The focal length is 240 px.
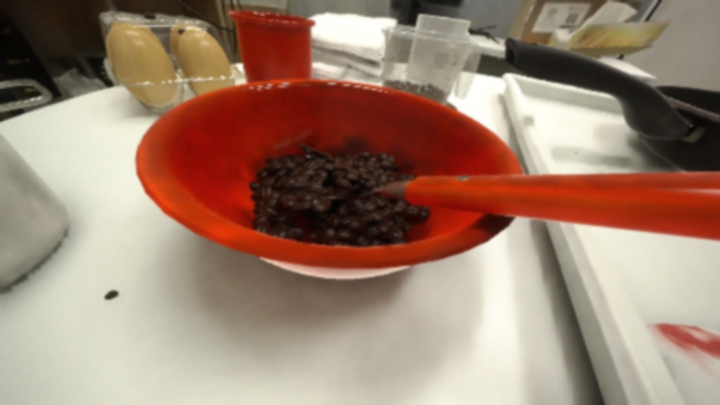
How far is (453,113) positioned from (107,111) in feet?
1.00

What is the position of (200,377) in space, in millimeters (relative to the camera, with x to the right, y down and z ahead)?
(-55, 60, 81)

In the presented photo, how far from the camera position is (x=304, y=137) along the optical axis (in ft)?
0.58

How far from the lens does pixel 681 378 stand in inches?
3.34

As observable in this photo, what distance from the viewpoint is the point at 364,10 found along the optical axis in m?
1.15

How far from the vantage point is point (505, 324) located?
0.352 feet

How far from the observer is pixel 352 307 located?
106mm

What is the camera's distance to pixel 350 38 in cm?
34.3

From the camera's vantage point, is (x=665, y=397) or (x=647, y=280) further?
(x=647, y=280)

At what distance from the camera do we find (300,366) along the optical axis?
0.285 feet

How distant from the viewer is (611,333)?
0.257 ft

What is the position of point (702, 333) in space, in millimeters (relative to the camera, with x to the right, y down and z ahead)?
(139, 54, 96)

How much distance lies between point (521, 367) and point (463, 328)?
0.02 meters

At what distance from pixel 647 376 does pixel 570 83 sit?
0.24 meters

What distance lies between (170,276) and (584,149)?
1.278 ft

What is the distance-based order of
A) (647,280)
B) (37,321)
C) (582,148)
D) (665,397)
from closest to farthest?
(665,397) < (37,321) < (647,280) < (582,148)

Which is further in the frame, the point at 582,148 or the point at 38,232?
the point at 582,148
